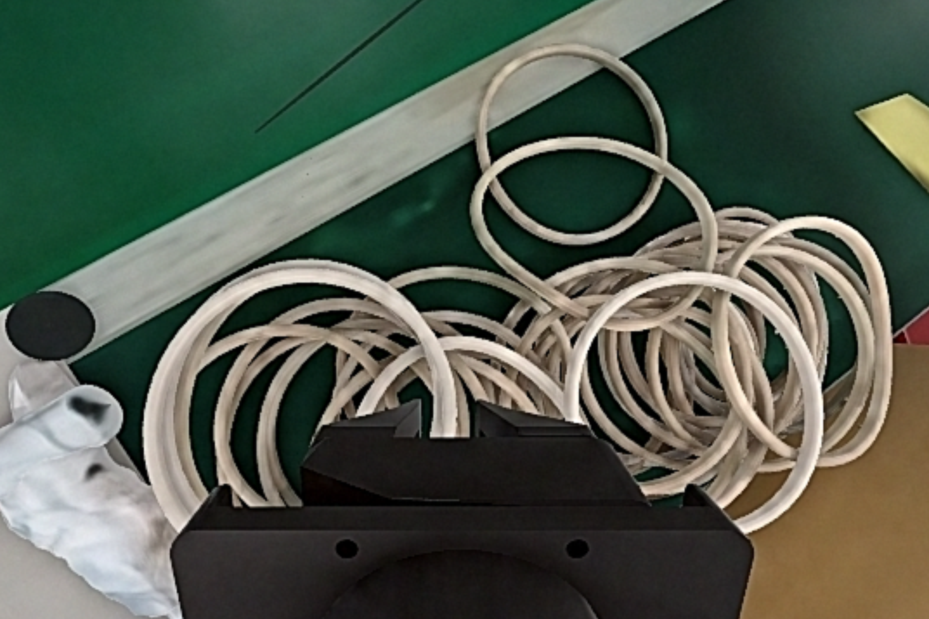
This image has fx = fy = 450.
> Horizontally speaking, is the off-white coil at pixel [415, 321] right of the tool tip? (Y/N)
N
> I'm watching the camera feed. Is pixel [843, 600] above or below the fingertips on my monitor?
In the image, pixel [843, 600] is below the fingertips.
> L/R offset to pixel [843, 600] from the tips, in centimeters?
Just about 20.1 centimeters right.
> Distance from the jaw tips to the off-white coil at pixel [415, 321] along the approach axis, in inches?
It's 1.5 inches.
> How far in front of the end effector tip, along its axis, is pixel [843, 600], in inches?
Close to 0.5 inches.
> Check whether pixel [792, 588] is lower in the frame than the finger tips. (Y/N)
Y.
